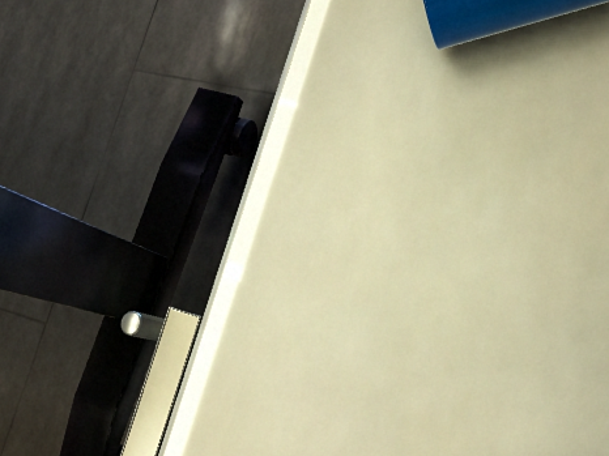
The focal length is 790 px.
Prompt: How far away does the surface at <336, 225> sit from the point where this was shot? Tell me briefly.
Response: Around 288 mm.

Prompt: Of the surface at <567, 94> and the surface at <49, 58>, which sits deeper in the scene? Tell me briefly.
Response: The surface at <49, 58> sits farther back.

Prompt: Which is the far one, the surface at <371, 407> or the surface at <39, 281>? Tell me briefly.
Response: Looks like the surface at <39, 281>.

Prompt: depth from camera for the surface at <502, 342>
Tell me briefly.
Response: It's 261 mm away.

Prompt: What is the depth value of the surface at <473, 94>? Tell me briefly.
Response: Its depth is about 283 mm.

